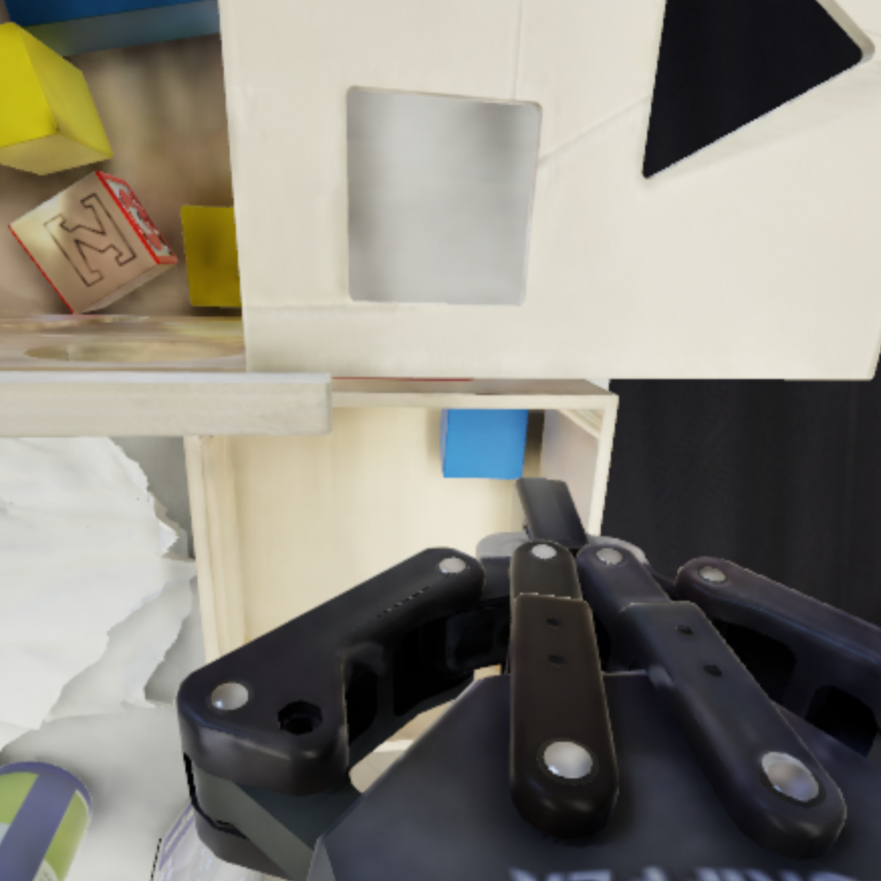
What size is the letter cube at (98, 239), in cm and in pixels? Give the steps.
Real size ~ 3.7 cm
Endpoints: (44, 274), (144, 211)
Apparent size = sqrt((144 - 44)**2 + (274 - 211)**2) = 118 px
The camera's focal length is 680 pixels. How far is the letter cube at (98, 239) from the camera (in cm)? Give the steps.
Depth = focal length * real size / apparent size = 680 * 3.7 / 118 = 21.3 cm
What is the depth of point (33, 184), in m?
0.215
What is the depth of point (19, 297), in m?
0.226
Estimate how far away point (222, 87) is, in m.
0.213
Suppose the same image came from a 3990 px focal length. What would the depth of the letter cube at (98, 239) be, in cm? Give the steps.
Depth = focal length * real size / apparent size = 3990 * 3.7 / 118 = 125.1 cm
